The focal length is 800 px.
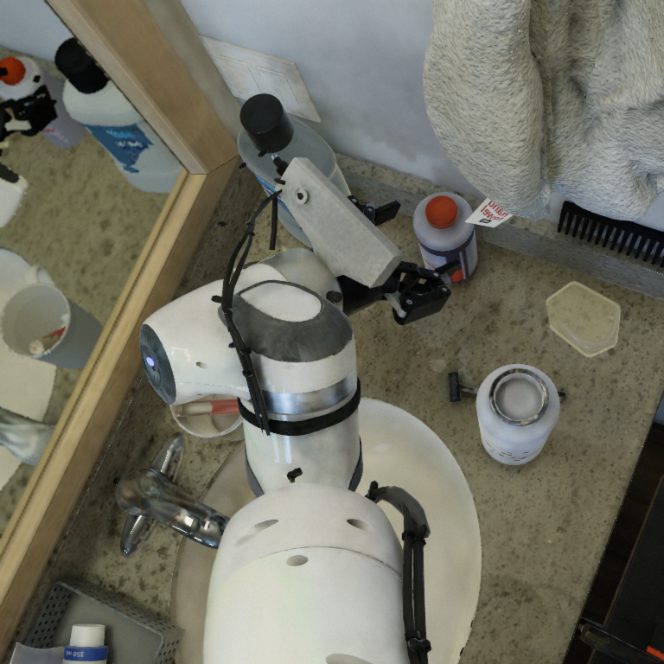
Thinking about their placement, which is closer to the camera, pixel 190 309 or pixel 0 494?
pixel 190 309

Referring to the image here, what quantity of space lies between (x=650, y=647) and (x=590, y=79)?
576 mm

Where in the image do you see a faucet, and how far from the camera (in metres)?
(133, 493), 0.871 metres

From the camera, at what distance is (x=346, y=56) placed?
28.99 inches

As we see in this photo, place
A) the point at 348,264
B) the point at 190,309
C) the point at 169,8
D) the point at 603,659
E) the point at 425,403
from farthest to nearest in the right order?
the point at 425,403 > the point at 603,659 > the point at 169,8 > the point at 348,264 > the point at 190,309

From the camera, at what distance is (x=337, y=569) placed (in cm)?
37.4

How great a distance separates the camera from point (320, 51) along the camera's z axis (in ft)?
2.46

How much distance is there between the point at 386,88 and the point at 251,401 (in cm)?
33.9

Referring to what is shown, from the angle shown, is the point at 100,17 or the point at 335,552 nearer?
the point at 335,552

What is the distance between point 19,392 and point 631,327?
2.177ft

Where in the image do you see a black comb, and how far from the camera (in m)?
[576, 208], 0.825 m

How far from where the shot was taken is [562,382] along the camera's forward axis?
36.23 inches

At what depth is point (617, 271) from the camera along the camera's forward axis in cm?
89.2

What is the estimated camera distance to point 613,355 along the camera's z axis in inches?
36.10

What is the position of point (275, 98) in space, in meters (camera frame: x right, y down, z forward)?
(-0.055, -0.225, 0.774)

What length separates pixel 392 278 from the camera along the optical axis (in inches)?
30.82

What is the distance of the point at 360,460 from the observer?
66.8 centimetres

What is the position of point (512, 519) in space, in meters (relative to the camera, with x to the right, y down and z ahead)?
(0.201, 0.208, 0.894)

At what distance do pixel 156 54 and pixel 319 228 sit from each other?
234 mm
